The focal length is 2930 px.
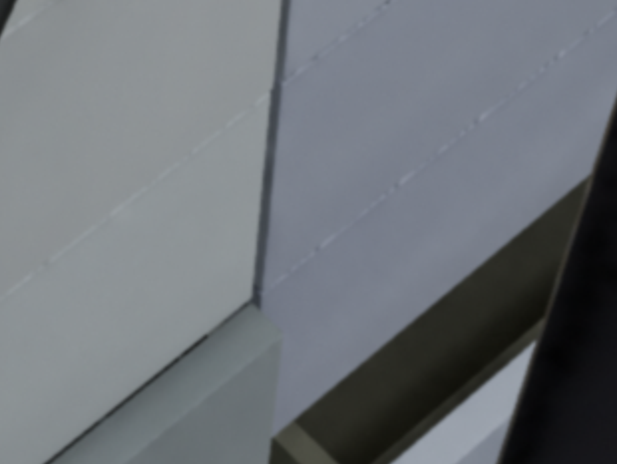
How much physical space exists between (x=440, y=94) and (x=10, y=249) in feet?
0.786

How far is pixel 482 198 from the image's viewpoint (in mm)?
1206

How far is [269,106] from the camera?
3.238 ft

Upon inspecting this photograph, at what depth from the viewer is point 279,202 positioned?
3.414 feet

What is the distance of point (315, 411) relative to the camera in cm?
136.1

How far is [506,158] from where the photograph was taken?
1194 millimetres

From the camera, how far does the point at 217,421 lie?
109.9 centimetres

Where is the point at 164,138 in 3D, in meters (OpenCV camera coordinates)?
(-0.046, -0.030, 0.927)

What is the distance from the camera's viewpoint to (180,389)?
1.071m

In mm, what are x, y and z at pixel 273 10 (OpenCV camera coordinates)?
(-11, -70, 922)

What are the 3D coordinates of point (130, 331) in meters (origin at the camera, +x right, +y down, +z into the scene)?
(-0.062, 0.035, 1.022)

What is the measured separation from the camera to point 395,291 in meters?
1.206

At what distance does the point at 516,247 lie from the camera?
1.412 m
